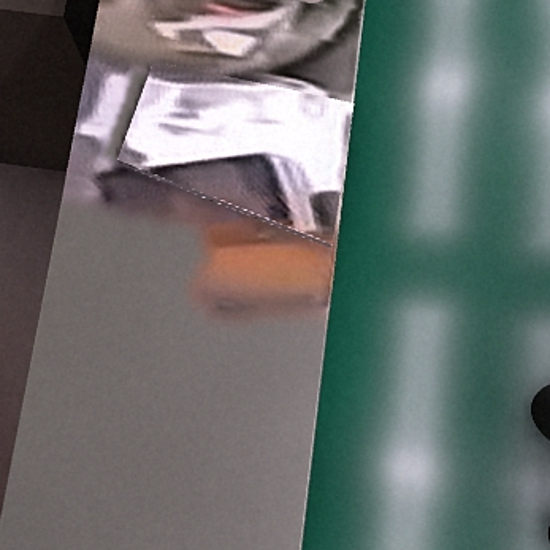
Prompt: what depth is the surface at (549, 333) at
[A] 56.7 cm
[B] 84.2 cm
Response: A

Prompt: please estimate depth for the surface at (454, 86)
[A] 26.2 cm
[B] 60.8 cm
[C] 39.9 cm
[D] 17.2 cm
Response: B

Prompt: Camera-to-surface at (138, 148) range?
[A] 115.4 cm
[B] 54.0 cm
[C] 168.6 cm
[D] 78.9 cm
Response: B

